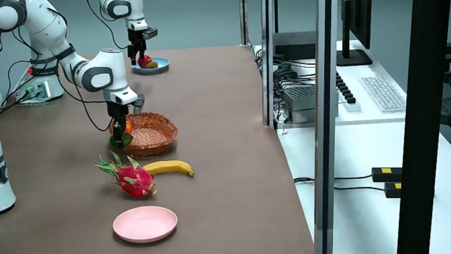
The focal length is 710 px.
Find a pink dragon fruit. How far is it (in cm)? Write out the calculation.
Pixel: (138, 180)
Edge pixels: (118, 183), (134, 160)
Size in pixels = √((134 - 118)² + (183 - 160)²) = 28 px
Actual size ≈ 9.6 cm
Distance from the camera = focal length × actual size / size in pixels = 710 × 9.6 / 28 = 243.4 cm
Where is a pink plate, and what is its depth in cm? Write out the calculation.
Pixel: (162, 220)
Edge pixels: (112, 224), (176, 224)
Size in pixels = 176 - 112 = 64 px
Actual size ≈ 19.5 cm
Distance from the camera = focal length × actual size / size in pixels = 710 × 19.5 / 64 = 216.3 cm
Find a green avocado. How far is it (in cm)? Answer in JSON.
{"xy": [127, 140], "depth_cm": 255.0}
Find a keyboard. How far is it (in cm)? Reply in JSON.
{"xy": [381, 94], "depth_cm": 316.8}
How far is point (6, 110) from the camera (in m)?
3.213
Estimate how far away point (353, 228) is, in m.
2.175
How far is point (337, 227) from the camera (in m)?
2.182
